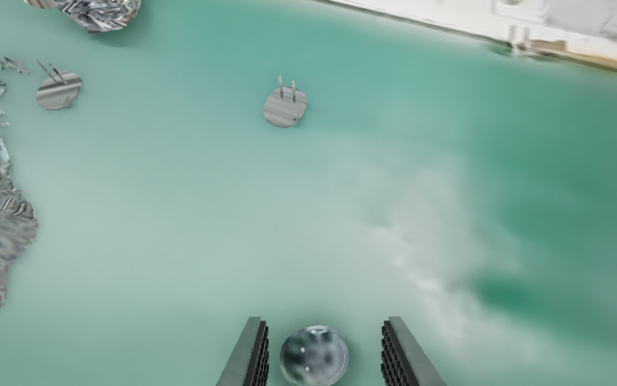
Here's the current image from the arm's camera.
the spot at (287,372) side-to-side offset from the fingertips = left by 1.4 centimeters
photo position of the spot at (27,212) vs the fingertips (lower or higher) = higher
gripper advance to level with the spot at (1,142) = 7.0 centimeters
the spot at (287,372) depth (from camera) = 15.8 centimeters
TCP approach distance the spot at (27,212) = 5.0 centimeters
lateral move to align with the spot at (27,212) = left by 14.2 centimeters
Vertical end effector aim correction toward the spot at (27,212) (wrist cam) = up
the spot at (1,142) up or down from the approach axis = up
